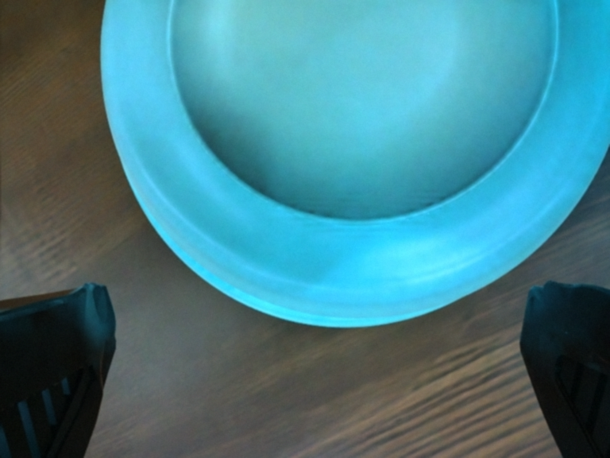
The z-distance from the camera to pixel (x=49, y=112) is 20.9 cm.
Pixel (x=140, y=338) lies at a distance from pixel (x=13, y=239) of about 7.8 cm.
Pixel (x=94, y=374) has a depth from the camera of 7.7 cm.
